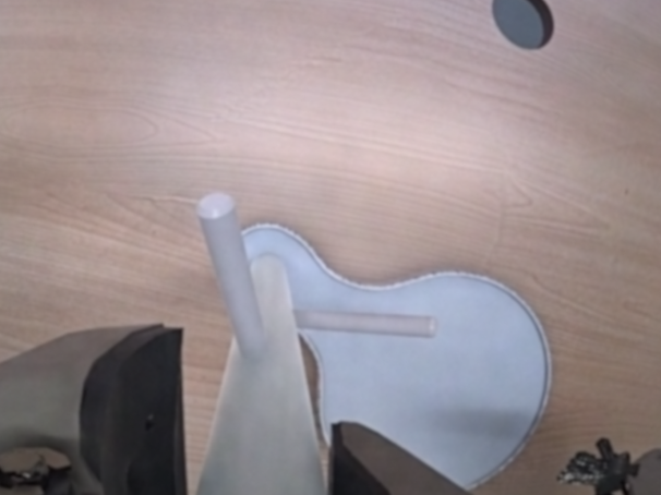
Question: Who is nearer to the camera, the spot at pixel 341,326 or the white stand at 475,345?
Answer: spot at pixel 341,326

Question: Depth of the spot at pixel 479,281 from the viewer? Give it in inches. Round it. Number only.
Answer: 12

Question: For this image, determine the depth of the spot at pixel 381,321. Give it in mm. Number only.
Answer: 156

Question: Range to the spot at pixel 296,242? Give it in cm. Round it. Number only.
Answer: 30

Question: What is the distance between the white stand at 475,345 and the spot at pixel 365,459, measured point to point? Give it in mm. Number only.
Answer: 272

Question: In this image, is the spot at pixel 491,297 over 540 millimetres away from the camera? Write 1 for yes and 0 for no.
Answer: 0

